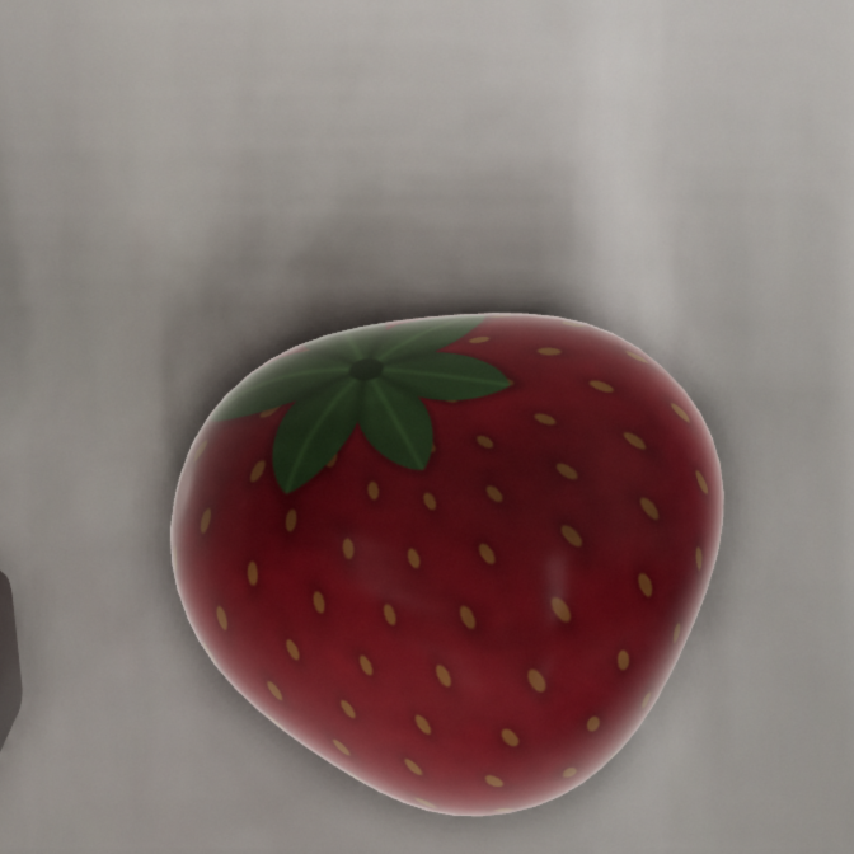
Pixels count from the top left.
How far away along the pointing direction is the surface at [228, 783] from the gripper fingertips?
2.1 centimeters
Find how much the surface at [228, 783] is above or below the end effector axis, per the wrist camera.
(1) down by 3.1 centimeters
(2) up by 3.1 centimeters
1
Should the TCP slide left or right to align with the surface at [228, 783]?
(1) left
(2) right
1
